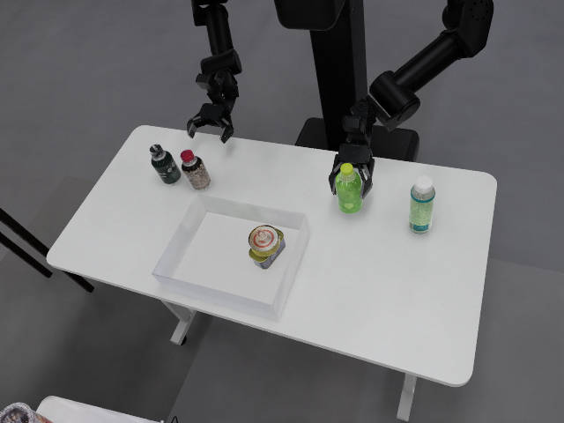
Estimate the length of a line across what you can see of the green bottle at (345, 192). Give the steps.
Actual span ≈ 5.8 cm
Opposite edges: (336, 193), (360, 191)
Apparent span = √((360 − 336)² + (193 − 191)²) = 24 px
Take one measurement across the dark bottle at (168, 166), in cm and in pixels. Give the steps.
Actual span ≈ 6.7 cm
Opposite edges: (156, 173), (176, 162)
Apparent span = √((176 − 156)² + (173 − 162)²) = 23 px
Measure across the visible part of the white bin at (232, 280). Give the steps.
Actual span ≈ 34.8 cm
Opposite edges: (173, 234), (297, 269)
Apparent span = √((297 − 173)² + (269 − 234)²) = 129 px
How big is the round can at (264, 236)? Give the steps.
Actual span ≈ 8.4 cm
Opposite edges: (264, 224), (264, 256)
Apparent span = 256 − 224 = 32 px
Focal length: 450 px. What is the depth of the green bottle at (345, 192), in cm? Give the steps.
Depth = focal length × actual span ÷ apparent span = 450 × 5.8 ÷ 24 = 108.8 cm
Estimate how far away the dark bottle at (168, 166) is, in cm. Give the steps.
Depth = focal length × actual span ÷ apparent span = 450 × 6.7 ÷ 23 = 131.1 cm
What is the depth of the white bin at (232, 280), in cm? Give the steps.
Depth = focal length × actual span ÷ apparent span = 450 × 34.8 ÷ 129 = 121.4 cm
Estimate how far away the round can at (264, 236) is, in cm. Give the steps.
Depth = focal length × actual span ÷ apparent span = 450 × 8.4 ÷ 32 = 118.1 cm
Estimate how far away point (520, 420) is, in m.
1.550
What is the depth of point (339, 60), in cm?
160.5
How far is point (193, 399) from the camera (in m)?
1.804
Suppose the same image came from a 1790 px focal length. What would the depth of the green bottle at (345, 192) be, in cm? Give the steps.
Depth = focal length × actual span ÷ apparent span = 1790 × 5.8 ÷ 24 = 432.6 cm
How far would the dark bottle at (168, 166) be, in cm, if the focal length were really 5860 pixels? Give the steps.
Depth = focal length × actual span ÷ apparent span = 5860 × 6.7 ÷ 23 = 1707.0 cm
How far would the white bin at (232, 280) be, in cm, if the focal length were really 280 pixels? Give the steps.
Depth = focal length × actual span ÷ apparent span = 280 × 34.8 ÷ 129 = 75.5 cm
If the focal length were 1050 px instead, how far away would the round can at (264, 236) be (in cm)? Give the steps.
Depth = focal length × actual span ÷ apparent span = 1050 × 8.4 ÷ 32 = 275.6 cm
